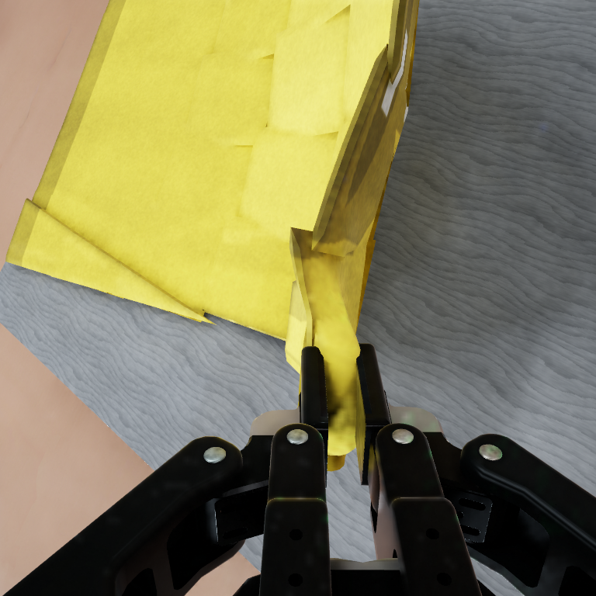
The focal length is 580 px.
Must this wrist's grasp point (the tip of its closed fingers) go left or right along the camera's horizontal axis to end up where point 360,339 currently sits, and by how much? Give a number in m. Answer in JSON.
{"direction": "right", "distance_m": 0.022}

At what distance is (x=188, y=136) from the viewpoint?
0.42m

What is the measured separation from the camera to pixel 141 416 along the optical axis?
0.38 meters

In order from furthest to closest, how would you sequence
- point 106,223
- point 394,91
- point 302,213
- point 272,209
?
point 106,223 → point 272,209 → point 302,213 → point 394,91

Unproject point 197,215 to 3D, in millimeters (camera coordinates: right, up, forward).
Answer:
(-69, 57, 396)

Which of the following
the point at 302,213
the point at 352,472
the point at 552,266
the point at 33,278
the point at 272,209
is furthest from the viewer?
the point at 33,278

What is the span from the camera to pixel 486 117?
306mm

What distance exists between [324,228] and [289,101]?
20.7 cm

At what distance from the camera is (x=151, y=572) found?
11.3cm

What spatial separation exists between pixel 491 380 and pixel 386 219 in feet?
0.35

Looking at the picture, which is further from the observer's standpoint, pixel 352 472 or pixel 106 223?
pixel 106 223

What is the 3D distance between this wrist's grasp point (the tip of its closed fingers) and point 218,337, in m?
0.20

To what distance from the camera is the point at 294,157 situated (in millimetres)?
343

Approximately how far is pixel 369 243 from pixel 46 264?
0.32m

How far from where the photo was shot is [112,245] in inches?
17.18

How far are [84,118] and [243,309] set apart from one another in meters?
0.27

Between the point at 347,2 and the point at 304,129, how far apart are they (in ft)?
0.23

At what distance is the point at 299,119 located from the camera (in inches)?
13.49

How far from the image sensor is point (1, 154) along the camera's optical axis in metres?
0.76

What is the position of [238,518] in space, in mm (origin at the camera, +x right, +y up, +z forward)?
(-13, -49, 128)

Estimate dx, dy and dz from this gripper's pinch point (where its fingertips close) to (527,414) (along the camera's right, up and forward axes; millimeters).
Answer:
(91, -29, 82)

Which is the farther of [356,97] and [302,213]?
[302,213]

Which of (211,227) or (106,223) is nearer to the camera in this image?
(211,227)

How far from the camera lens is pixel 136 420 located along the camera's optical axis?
1.259 feet

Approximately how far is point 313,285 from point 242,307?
183 millimetres

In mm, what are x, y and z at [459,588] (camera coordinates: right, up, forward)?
(26, -47, 94)

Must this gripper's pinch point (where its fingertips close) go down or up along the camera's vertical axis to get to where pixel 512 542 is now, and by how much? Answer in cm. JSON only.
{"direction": "down", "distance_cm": 3.3}
